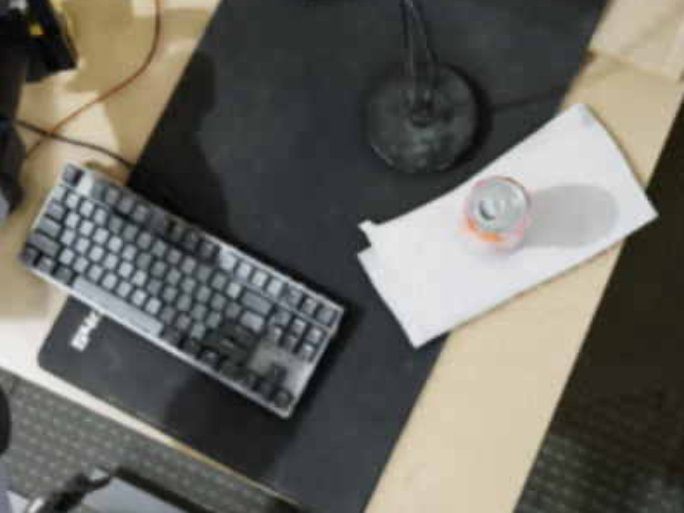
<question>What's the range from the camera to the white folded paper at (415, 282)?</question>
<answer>111.8 cm.</answer>
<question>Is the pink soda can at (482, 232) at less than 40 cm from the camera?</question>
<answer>no</answer>
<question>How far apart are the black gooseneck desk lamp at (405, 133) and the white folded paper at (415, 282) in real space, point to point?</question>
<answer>Around 16.1 cm, point to point.</answer>
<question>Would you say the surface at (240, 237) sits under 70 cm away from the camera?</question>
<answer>no</answer>
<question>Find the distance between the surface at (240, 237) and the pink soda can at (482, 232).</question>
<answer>I'd say 29.1 cm.</answer>
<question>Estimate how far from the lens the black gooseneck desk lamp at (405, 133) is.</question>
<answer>Approximately 113.1 cm.</answer>
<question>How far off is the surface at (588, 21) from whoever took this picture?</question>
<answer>The surface at (588, 21) sits about 112.0 cm away.</answer>
